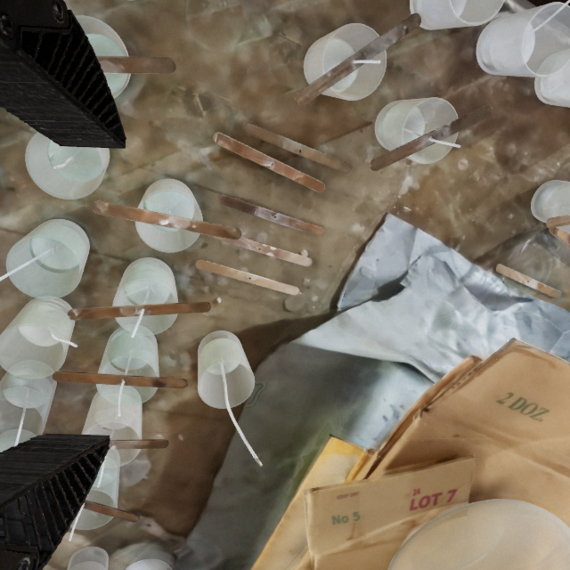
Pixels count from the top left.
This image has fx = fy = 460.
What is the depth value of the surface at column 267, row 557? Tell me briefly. Roughly 527 mm from the viewpoint.
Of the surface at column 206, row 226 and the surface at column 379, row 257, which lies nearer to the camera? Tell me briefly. Closer: the surface at column 206, row 226
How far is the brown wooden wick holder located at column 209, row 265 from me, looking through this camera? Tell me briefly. About 478 mm.
